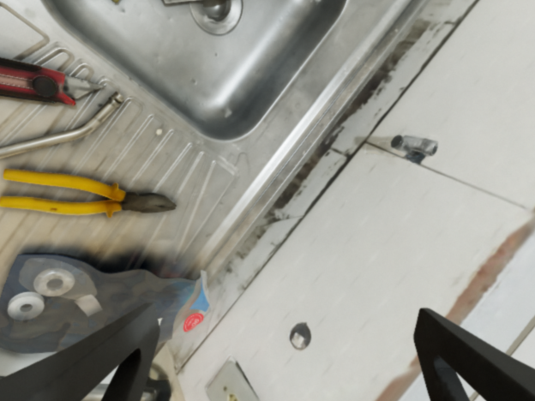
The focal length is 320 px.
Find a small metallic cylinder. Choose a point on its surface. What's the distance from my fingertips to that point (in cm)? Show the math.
Where the fingertips would meet: pixel (285, 318), depth ≈ 11.3 cm
Small metallic cylinder: pixel (417, 146), depth ≈ 49.6 cm
Ahead = object depth − fingertip depth = 49.6 − 11.3 = 38.3 cm
Right of the fingertips ≈ 21.4 cm
Down from the fingertips ≈ -13.0 cm
Straight-line distance = √(ahead² + right² + down²) = √(38.3² + 21.4² + (-13.0)²) = 45.8 cm
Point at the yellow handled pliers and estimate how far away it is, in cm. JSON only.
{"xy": [156, 201], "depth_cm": 50.0}
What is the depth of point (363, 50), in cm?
58.6
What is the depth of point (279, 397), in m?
0.483
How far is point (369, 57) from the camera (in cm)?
59.4
